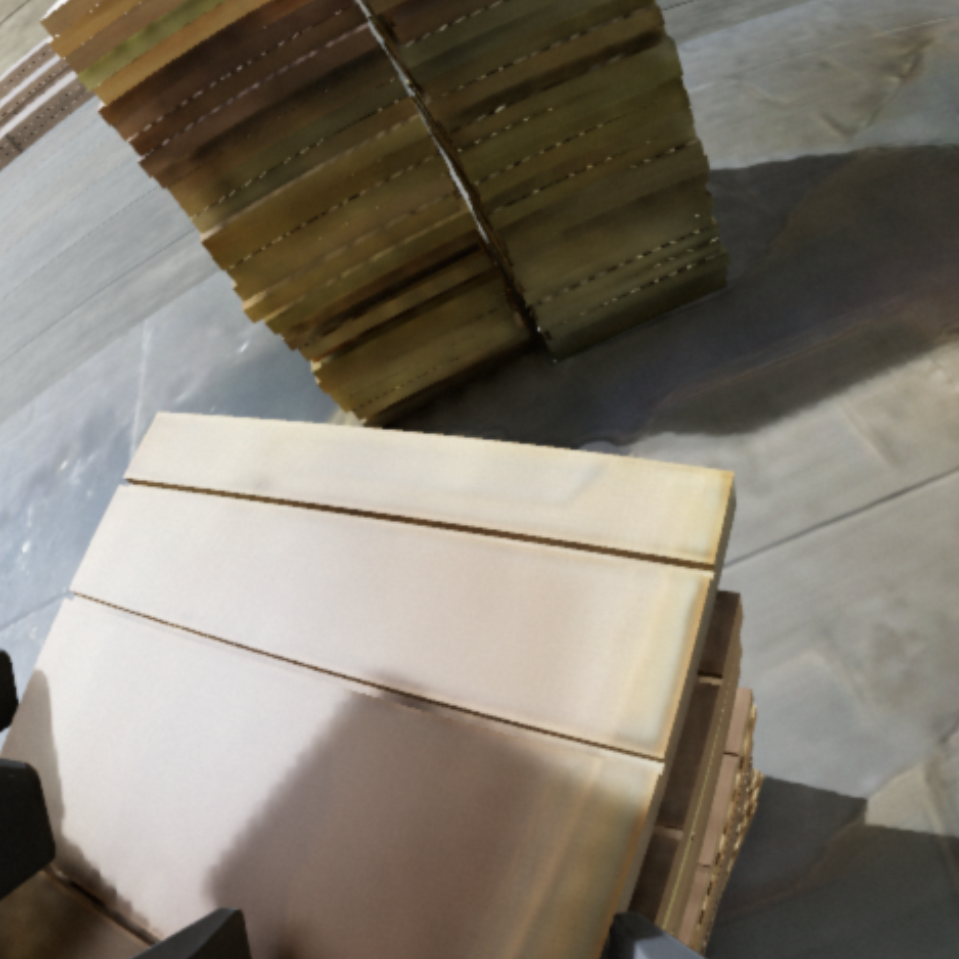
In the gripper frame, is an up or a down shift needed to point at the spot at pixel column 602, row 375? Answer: Move up.
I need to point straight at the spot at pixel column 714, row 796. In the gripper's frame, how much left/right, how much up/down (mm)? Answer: You'd move 62mm right and 21mm down.
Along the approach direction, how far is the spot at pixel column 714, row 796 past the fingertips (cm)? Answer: 7.4cm from the fingertips.
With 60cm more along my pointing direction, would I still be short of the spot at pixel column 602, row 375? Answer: No.
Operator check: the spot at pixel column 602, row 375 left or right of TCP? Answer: The spot at pixel column 602, row 375? right.
